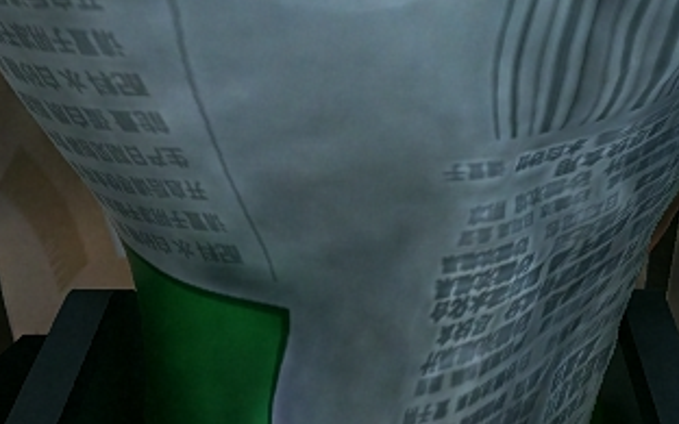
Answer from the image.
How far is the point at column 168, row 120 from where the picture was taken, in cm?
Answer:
8.7 cm
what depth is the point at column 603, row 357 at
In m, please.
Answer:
0.093 m
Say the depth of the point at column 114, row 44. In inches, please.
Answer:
3.2 in
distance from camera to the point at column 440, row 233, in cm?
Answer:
8.4 cm
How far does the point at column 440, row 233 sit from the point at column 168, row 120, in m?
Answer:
0.025 m
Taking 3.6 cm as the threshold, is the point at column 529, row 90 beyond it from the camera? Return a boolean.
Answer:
True
